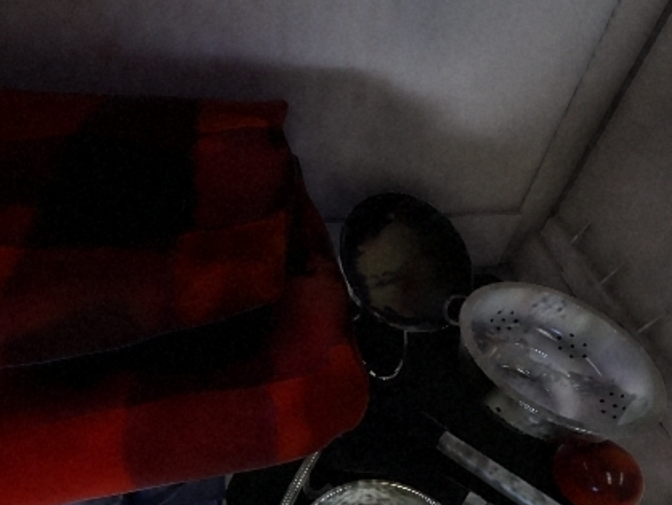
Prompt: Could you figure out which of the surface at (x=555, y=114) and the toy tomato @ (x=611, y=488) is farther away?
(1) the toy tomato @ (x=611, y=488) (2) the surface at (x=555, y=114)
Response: 2

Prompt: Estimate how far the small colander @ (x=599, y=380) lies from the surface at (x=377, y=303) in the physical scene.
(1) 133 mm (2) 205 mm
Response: 1

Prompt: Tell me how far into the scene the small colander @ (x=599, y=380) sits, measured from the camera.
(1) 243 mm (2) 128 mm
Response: 1

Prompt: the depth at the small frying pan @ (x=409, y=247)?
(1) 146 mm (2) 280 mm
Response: 2

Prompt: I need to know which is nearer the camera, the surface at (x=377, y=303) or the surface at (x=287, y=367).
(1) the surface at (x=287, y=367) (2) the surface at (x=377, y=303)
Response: 1

